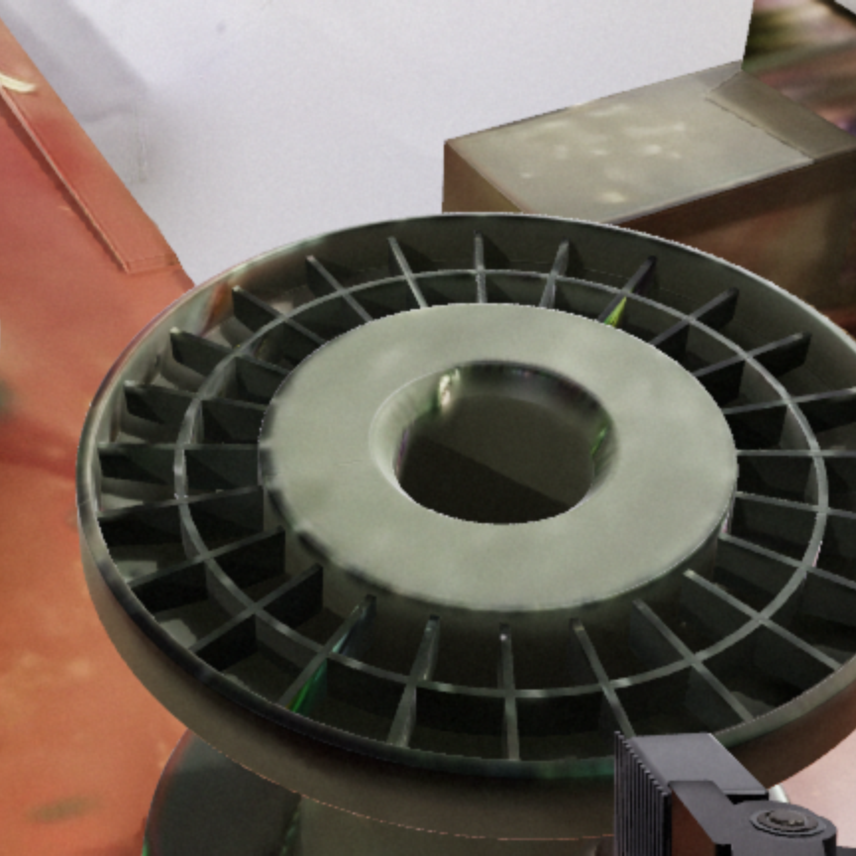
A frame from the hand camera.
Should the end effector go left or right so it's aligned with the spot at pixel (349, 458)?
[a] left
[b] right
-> b
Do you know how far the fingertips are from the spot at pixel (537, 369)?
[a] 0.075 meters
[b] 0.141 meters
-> b
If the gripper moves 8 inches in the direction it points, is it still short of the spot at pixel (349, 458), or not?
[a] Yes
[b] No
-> b
